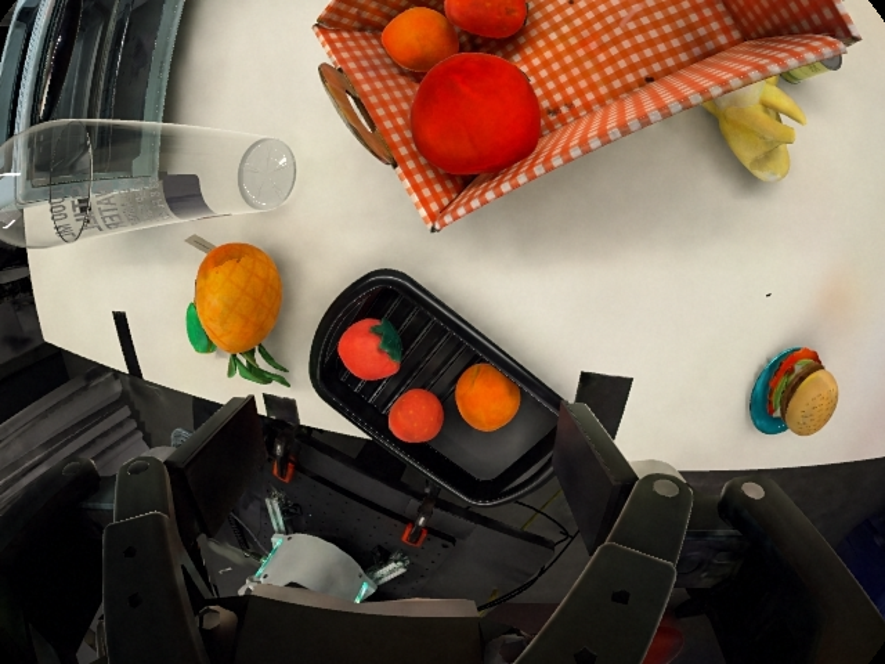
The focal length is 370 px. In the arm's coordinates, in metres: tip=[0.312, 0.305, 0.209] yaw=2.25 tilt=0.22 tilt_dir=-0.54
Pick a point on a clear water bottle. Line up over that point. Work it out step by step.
Clear water bottle: at (249, 174)
Going straight down, the gripper lands at: (480, 279)
Gap right in the image ≈ -0.168 m
Gap up in the image ≈ 0.093 m
Image right, in the arm's axes = (cos(yaw), sin(yaw)) = (cos(2.25), sin(2.25)) = (-0.628, 0.778)
Image up, in the arm's axes = (-sin(yaw), cos(yaw)) = (-0.778, -0.628)
Move = gap right · image right + gap up · image up = -0.168 · (-0.628, 0.778) + 0.093 · (-0.778, -0.628) = (0.033, -0.189) m
New position = tip + move = (0.312, 0.305) + (0.033, -0.189) = (0.345, 0.116) m
Distance to move = √(0.033² + (-0.189)²) = 0.192 m
Lined up before moving (within 0.02 m)? 0.192 ≥ 0.02, so no
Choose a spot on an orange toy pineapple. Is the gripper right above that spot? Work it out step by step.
Orange toy pineapple: at (238, 305)
Going straight down, the gripper lands at: (480, 279)
Gap right in the image ≈ -0.192 m
Gap up in the image ≈ -0.011 m
Image right, in the arm's axes = (cos(yaw), sin(yaw)) = (cos(2.25), sin(2.25)) = (-0.628, 0.778)
Image up, in the arm's axes = (-sin(yaw), cos(yaw)) = (-0.778, -0.628)
Move = gap right · image right + gap up · image up = -0.192 · (-0.628, 0.778) + (-0.011) · (-0.778, -0.628) = (0.129, -0.142) m
New position = tip + move = (0.312, 0.305) + (0.129, -0.142) = (0.441, 0.163) m
Distance to move = √(0.129² + (-0.142)²) = 0.192 m
Lined up (within 0.02 m)? 0.192 ≥ 0.02, so no
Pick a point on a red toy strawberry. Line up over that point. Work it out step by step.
Red toy strawberry: at (378, 354)
Going straight down, the gripper lands at: (480, 279)
Gap right in the image ≈ -0.074 m
Gap up in the image ≈ -0.053 m
Image right, in the arm's axes = (cos(yaw), sin(yaw)) = (cos(2.25), sin(2.25)) = (-0.628, 0.778)
Image up, in the arm's axes = (-sin(yaw), cos(yaw)) = (-0.778, -0.628)
Move = gap right · image right + gap up · image up = -0.074 · (-0.628, 0.778) + (-0.053) · (-0.778, -0.628) = (0.088, -0.024) m
New position = tip + move = (0.312, 0.305) + (0.088, -0.024) = (0.400, 0.281) m
Distance to move = √(0.088² + (-0.024)²) = 0.091 m
Lined up before moving (within 0.02 m)? 0.091 ≥ 0.02, so no
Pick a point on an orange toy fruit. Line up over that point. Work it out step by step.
Orange toy fruit: at (497, 404)
Going straight down, the gripper lands at: (480, 279)
Gap right in the image ≈ 0.022 m
Gap up in the image ≈ -0.090 m
Image right, in the arm's axes = (cos(yaw), sin(yaw)) = (cos(2.25), sin(2.25)) = (-0.628, 0.778)
Image up, in the arm's axes = (-sin(yaw), cos(yaw)) = (-0.778, -0.628)
Move = gap right · image right + gap up · image up = 0.022 · (-0.628, 0.778) + (-0.090) · (-0.778, -0.628) = (0.056, 0.074) m
New position = tip + move = (0.312, 0.305) + (0.056, 0.074) = (0.368, 0.379) m
Distance to move = √(0.056² + 0.074²) = 0.093 m
Lined up before moving (within 0.02 m)? 0.093 ≥ 0.02, so no
